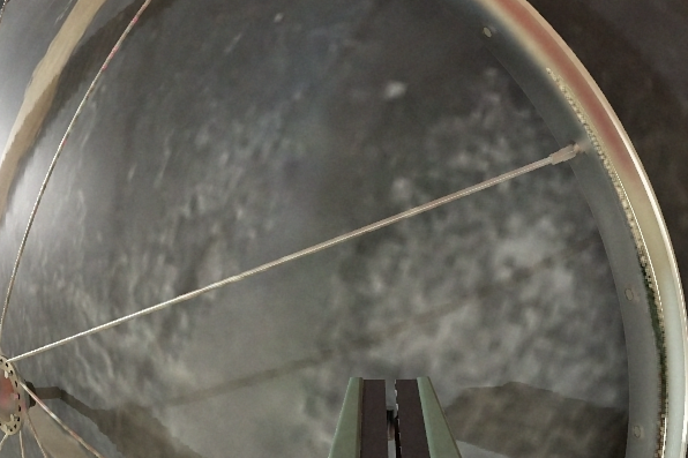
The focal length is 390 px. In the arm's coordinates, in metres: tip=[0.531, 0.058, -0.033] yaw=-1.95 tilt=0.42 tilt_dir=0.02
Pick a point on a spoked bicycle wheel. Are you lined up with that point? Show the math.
Spoked bicycle wheel: at (499, 25)
Where the gripper would land: (396, 393)
Offset right in the picture ≈ 0.043 m
Offset up in the picture ≈ 0.129 m
Picture right, in the arm's axes = (cos(yaw), sin(yaw)) = (cos(-1.95), sin(-1.95)) = (-0.370, -0.929)
Picture up, in the arm's axes = (-sin(yaw), cos(yaw)) = (0.929, -0.370)
Move = offset right · picture right + offset up · picture up = 0.043 · (-0.370, -0.929) + 0.129 · (0.929, -0.370) = (0.104, -0.088) m
Goal = tip + move = (0.531, 0.058) + (0.104, -0.088) = (0.635, -0.030) m
Length of the move = √(0.104² + (-0.088)²) = 0.136 m
Lined up (within 0.02 m)? 0.136 ≥ 0.02, so no
